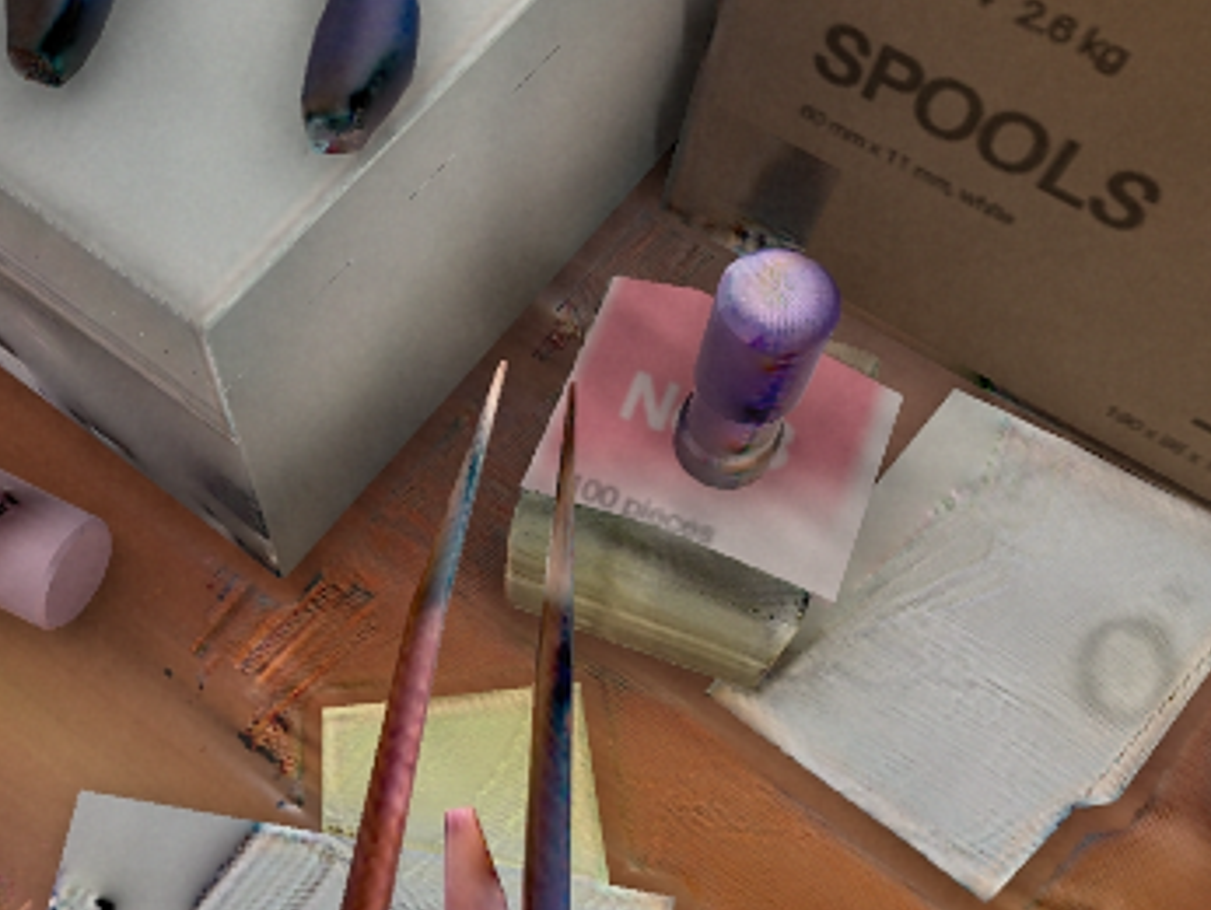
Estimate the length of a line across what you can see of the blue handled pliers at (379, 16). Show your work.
Physical span: about 1.6 cm
Opposite edges: (322, 14), (419, 18)
Apparent span = sqrt((419 - 322)^2 + (18 - 14)^2) = 97 px
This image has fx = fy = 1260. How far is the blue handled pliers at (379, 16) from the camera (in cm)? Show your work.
Distance from the camera = focal length * physical span / apparent span = 1260 * 1.6 / 97 = 20.8 cm
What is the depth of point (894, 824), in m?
0.279
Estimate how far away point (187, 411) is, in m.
0.242
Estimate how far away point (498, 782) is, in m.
0.286
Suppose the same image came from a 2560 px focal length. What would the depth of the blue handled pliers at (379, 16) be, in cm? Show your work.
Distance from the camera = focal length * physical span / apparent span = 2560 * 1.6 / 97 = 42.2 cm
